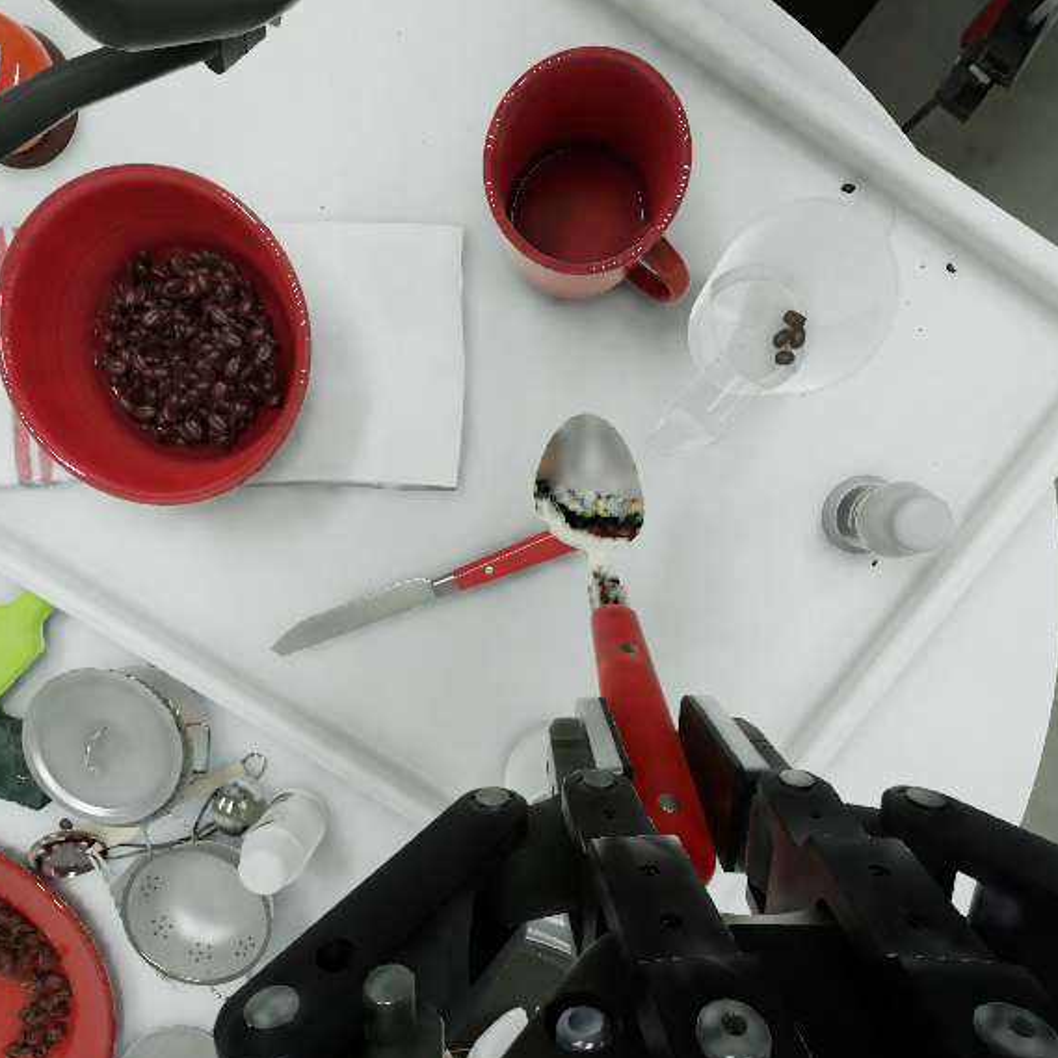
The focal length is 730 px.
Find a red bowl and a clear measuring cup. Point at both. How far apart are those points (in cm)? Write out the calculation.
Red bowl: at (101, 233), depth ≈ 37.9 cm
Clear measuring cup: at (837, 296), depth ≈ 36.3 cm
Offset across the image ≈ 37.9 cm
Depth offset = 37.9 − 36.3 = 1.6 cm
Distance = √(offset across the image² + depth offset²) = √(37.9² + 1.6²) = 37.9 cm
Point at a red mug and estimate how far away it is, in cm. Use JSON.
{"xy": [586, 168], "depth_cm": 38.8}
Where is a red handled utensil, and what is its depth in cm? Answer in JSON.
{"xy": [584, 501], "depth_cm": 26.7}
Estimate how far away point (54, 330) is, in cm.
39.1
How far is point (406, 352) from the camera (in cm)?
40.9
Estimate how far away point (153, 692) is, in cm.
42.9
